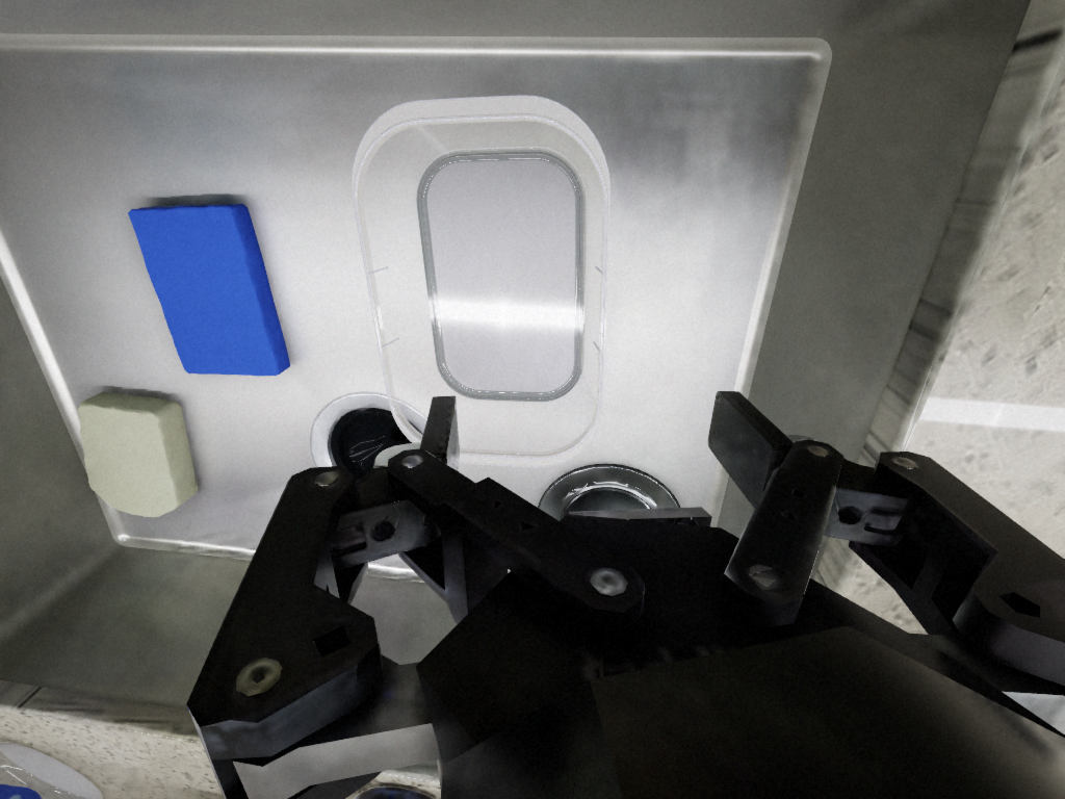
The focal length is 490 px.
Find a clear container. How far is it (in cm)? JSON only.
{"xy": [455, 284], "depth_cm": 31.7}
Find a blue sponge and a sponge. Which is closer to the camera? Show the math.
Blue sponge: pixel (237, 304), depth ≈ 32.8 cm
Sponge: pixel (159, 464), depth ≈ 38.7 cm
Depths: 32.8 < 38.7
Closer: blue sponge
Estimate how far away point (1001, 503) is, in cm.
16.8
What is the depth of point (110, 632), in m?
0.37
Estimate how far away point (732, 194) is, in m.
0.27
